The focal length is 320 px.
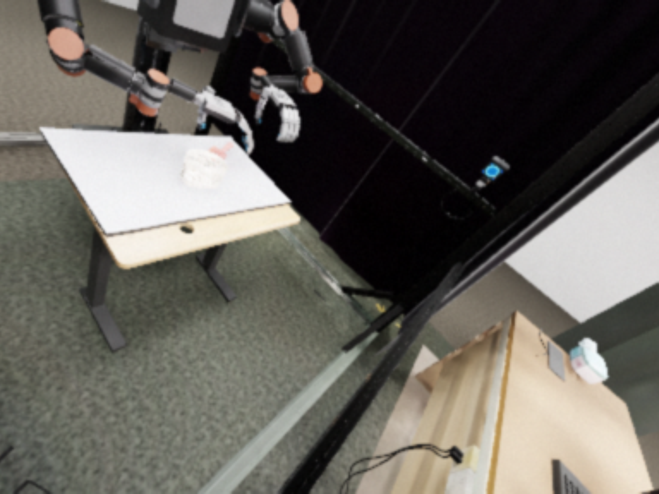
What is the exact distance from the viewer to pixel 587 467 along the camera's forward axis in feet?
3.758

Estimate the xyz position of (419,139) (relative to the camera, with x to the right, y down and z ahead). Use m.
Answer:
(0.517, -0.643, 2.005)

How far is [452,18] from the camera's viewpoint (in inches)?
69.97

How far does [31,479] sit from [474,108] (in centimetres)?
241.1

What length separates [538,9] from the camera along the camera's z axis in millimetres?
1602

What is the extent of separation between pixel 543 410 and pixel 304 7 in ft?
8.463

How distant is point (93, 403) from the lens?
1055 millimetres

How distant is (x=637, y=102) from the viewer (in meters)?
1.335

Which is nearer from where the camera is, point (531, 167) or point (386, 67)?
point (531, 167)

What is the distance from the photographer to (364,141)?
7.198 ft

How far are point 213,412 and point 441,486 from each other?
0.868m

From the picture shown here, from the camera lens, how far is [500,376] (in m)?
1.304

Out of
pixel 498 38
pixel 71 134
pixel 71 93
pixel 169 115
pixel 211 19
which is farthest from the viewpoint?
pixel 169 115

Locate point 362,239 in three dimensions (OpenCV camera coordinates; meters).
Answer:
(0.217, -0.054, 2.353)

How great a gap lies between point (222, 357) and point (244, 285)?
488 millimetres

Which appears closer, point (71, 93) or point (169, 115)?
point (71, 93)

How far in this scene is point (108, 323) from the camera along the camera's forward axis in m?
1.244
